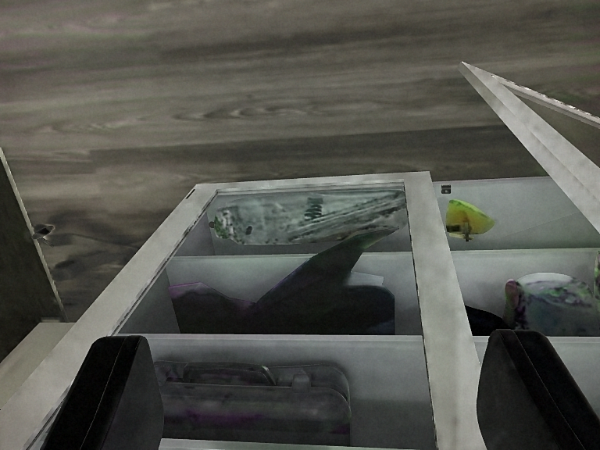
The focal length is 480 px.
Tell me the distance from the camera to the spot at <304, 38>. Use metres. Leave out the unit.
=> 1.23
What is the depth value of the spot at <473, 342>? Use metres. Leave out the unit.
=> 0.64
The spot at <15, 110> and the spot at <458, 93>: which of them is farther from the lens?
=> spot at <15, 110>
